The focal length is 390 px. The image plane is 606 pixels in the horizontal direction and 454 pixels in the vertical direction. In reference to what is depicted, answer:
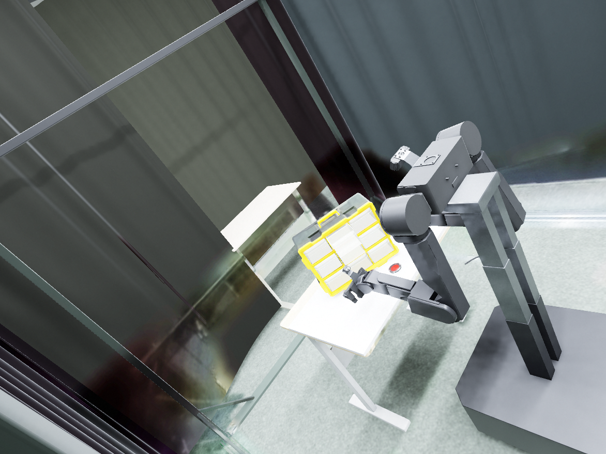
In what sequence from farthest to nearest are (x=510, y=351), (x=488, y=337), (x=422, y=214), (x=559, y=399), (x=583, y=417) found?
(x=488, y=337)
(x=510, y=351)
(x=559, y=399)
(x=583, y=417)
(x=422, y=214)

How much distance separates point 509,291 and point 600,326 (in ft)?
2.02

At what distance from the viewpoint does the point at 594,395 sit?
4.528 ft

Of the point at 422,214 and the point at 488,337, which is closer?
the point at 422,214

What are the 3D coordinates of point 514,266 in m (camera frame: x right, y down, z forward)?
(0.753, 0.139, 1.340)

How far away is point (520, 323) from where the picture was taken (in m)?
1.38

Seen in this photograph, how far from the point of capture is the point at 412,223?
1112 mm

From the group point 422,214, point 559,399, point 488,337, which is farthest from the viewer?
point 488,337

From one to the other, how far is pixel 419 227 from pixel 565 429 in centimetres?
96.9

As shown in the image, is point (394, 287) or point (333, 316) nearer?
point (394, 287)

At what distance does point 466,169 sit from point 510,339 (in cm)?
94.5

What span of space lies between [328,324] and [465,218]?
789 mm

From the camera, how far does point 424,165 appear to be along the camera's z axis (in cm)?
121.7

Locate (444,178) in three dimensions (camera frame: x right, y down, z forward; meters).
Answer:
(0.443, -0.150, 1.184)

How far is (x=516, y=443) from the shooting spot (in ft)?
5.08

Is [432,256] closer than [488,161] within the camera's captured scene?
Yes

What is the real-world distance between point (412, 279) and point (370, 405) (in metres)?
0.85

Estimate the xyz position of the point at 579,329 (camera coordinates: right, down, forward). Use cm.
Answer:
(117.8, 43.6, 159.4)

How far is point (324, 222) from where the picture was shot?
1793 millimetres

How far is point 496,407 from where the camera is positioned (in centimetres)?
153.5

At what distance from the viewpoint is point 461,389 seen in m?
1.67

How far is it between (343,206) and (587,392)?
3.934 feet

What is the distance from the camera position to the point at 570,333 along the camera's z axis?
160.1 cm
